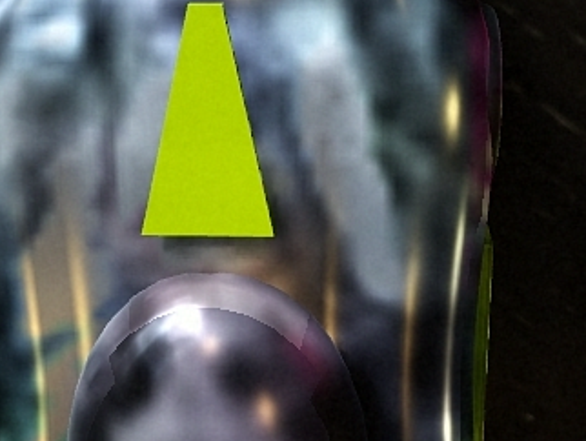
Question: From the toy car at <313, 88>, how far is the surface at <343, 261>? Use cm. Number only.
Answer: 1.6

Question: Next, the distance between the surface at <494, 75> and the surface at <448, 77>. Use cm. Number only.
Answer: 0.5

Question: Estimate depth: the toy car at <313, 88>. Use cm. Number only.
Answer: 11.2

